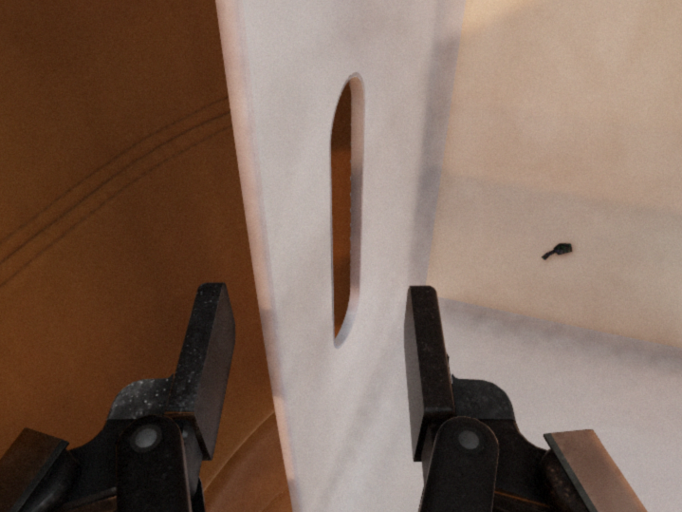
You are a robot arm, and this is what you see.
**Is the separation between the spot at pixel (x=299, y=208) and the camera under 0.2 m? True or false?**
true

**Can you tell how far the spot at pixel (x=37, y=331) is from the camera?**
Estimated at 0.160 m.

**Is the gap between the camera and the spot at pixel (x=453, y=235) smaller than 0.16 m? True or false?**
false

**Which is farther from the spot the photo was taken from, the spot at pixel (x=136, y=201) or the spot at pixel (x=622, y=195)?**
Probably the spot at pixel (x=622, y=195).

